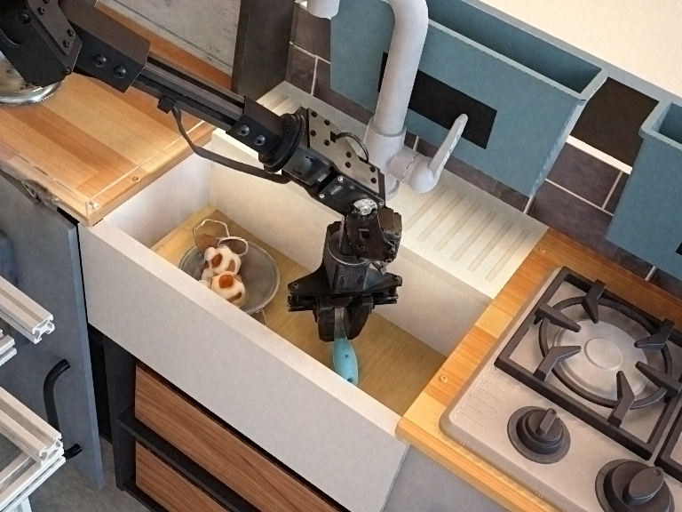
Of the knob at (549, 428) and the tap lever at (424, 171), the one with the larger depth is the tap lever.
The estimated depth of the spot at pixel (634, 325) from the camera is 73.6 cm.
The camera is separated from the spot at pixel (469, 417) by 64.8 cm.
The tap lever at (424, 171) and the spot at pixel (210, 311) are 22.5 cm apart.
